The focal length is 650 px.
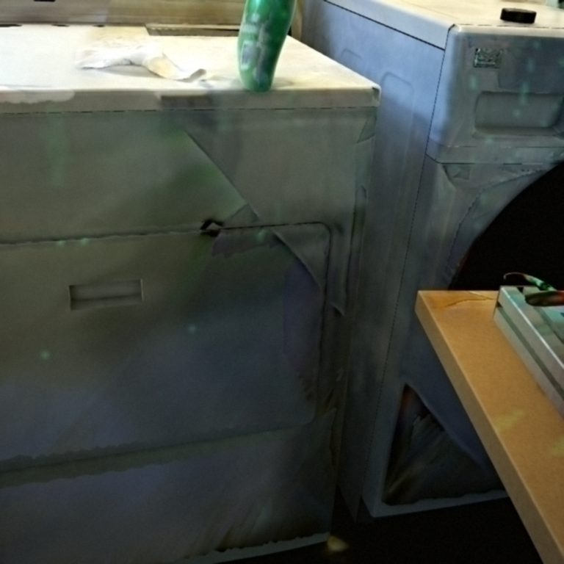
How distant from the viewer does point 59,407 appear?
3.209ft

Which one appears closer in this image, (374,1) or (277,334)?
(277,334)

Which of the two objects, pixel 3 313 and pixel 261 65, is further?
pixel 3 313

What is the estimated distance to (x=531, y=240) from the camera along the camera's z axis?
1.010 metres

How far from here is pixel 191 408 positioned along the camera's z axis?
1049mm

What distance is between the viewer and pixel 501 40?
88.1 centimetres

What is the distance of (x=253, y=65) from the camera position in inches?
31.57

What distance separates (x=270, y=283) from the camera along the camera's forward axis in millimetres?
975

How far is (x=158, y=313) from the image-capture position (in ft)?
3.104

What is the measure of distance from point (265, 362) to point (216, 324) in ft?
0.377

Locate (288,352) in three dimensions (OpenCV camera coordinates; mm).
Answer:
(10, 114, 1048)

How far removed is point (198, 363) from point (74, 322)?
20.1 centimetres

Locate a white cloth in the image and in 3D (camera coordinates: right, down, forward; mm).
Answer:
(155, 59), at (-174, -305, 891)

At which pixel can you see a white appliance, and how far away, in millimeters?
[140, 308], 934 millimeters

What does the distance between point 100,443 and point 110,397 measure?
0.092 m

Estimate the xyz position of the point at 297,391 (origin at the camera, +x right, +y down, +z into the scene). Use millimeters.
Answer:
(25, 185, 1094)

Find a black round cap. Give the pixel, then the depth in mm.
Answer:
(527, 18), 950 mm

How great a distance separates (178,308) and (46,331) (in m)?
0.186

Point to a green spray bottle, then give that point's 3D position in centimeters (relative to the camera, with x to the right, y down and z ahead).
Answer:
(262, 31), at (-2.4, -30.5, 78.8)

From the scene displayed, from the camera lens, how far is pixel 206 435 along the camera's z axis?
42.72 inches

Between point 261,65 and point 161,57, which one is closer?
point 261,65
